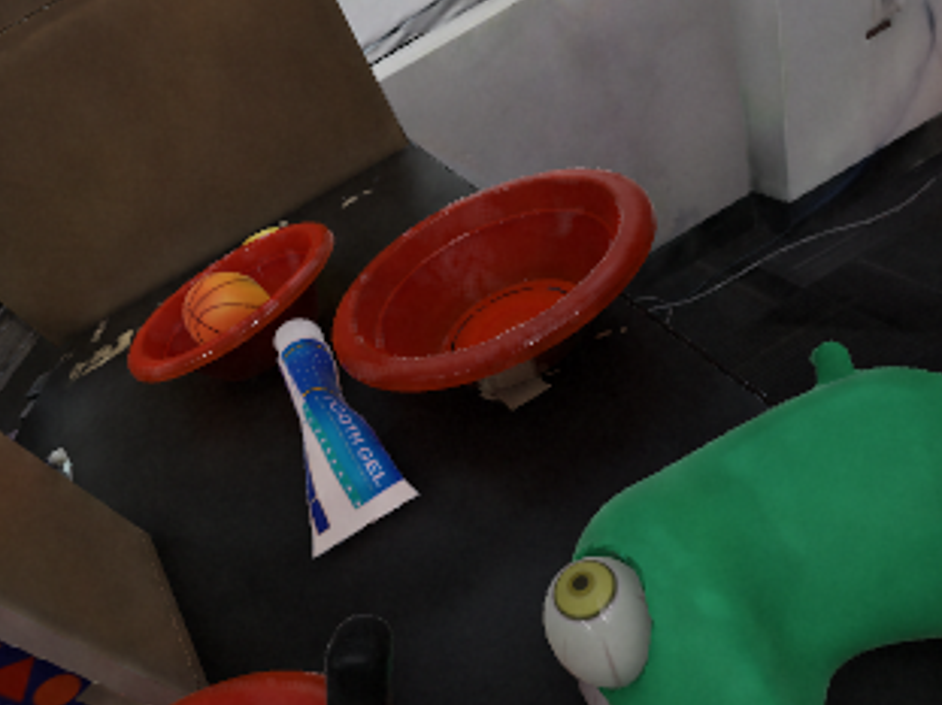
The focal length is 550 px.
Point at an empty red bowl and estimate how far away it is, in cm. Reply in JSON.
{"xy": [501, 225], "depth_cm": 34.3}
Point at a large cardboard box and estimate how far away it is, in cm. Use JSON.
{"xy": [195, 101], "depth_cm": 59.2}
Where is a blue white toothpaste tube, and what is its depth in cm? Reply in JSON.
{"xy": [352, 482], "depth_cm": 25.7}
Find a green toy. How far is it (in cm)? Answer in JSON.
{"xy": [695, 585], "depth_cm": 11.4}
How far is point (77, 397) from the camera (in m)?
0.529
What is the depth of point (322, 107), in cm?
63.1
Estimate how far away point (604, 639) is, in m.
0.114
